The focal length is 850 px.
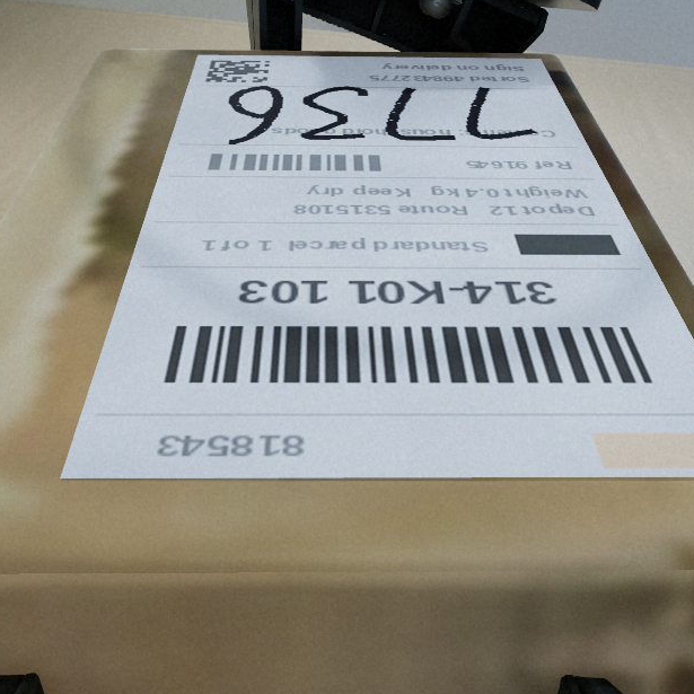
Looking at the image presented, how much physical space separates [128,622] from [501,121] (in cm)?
11.6

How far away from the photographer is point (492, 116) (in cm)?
16.3

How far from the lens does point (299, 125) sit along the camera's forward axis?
0.518 feet

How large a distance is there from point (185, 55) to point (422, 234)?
0.088 meters

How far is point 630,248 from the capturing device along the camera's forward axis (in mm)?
125

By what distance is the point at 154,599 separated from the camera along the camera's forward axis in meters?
0.080

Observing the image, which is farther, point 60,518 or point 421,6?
point 421,6

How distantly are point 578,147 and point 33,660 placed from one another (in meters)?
0.120

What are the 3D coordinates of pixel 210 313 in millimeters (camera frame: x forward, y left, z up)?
(111, 18, 4)

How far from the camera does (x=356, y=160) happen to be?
147 millimetres

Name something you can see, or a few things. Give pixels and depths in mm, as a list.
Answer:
- parcel (212, 521): 83 mm

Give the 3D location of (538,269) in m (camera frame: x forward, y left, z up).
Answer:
(0.121, -0.027, 0.011)

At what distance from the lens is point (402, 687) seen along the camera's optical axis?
0.091 m

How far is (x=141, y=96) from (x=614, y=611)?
5.19 inches

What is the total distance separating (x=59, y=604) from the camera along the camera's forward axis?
0.080 meters

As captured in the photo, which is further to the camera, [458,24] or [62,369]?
[458,24]

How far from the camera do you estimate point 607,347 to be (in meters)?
0.106

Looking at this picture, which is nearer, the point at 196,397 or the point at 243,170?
the point at 196,397
